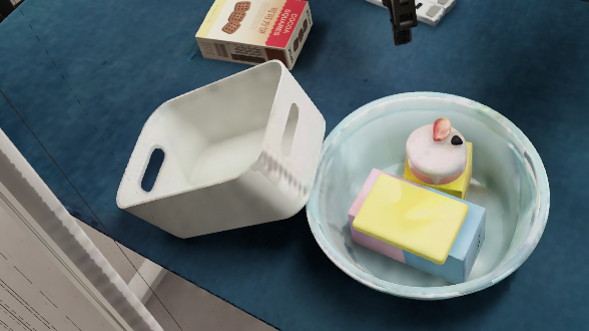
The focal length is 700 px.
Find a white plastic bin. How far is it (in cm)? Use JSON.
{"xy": [214, 132], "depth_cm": 94.6}
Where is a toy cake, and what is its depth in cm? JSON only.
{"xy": [425, 144], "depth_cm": 78.8}
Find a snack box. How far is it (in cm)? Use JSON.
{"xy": [260, 23], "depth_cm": 104.9}
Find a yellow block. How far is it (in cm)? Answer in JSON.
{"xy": [417, 224], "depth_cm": 74.9}
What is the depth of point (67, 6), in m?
1.264
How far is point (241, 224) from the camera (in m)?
0.808
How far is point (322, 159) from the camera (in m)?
0.812
